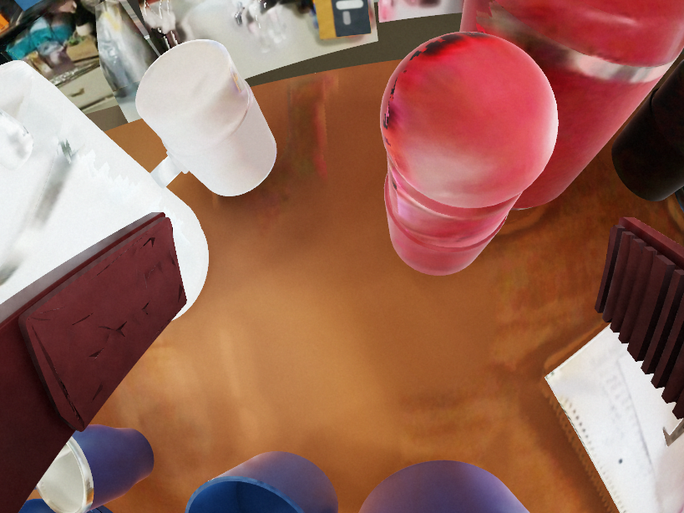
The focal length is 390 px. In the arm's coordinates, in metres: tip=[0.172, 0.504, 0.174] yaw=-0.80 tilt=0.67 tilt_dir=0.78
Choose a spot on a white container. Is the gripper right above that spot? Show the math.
White container: pixel (198, 99)
Going straight down, the gripper lands at: (397, 334)
Error right in the picture ≈ -0.115 m
Error up in the picture ≈ 0.117 m
Picture right, in the arm's axes = (cos(yaw), sin(yaw)) = (cos(-0.80), sin(-0.80)) = (0.697, -0.717)
Picture up, in the arm's axes = (-sin(yaw), cos(yaw)) = (0.717, 0.697)
Move = error right × picture right + error up × picture up = -0.115 × (0.697, -0.717) + 0.117 × (0.717, 0.697) = (0.004, 0.164) m
New position = tip + move = (0.172, 0.504) + (0.004, 0.164) = (0.176, 0.668) m
Length of the move = √(0.004² + 0.164²) = 0.164 m
Lined up (within 0.02 m)? 0.164 ≥ 0.02, so no
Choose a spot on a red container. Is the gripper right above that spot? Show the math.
Red container: pixel (457, 91)
Going straight down, the gripper lands at: (397, 334)
Error right in the picture ≈ 0.021 m
Error up in the picture ≈ 0.063 m
Picture right, in the arm's axes = (cos(yaw), sin(yaw)) = (cos(-0.80), sin(-0.80)) = (0.697, -0.717)
Picture up, in the arm's axes = (-sin(yaw), cos(yaw)) = (0.717, 0.697)
Move = error right × picture right + error up × picture up = 0.021 × (0.697, -0.717) + 0.063 × (0.717, 0.697) = (0.060, 0.029) m
New position = tip + move = (0.172, 0.504) + (0.060, 0.029) = (0.232, 0.533) m
Length of the move = √(0.060² + 0.029²) = 0.067 m
Lined up (within 0.02 m)? 0.067 ≥ 0.02, so no
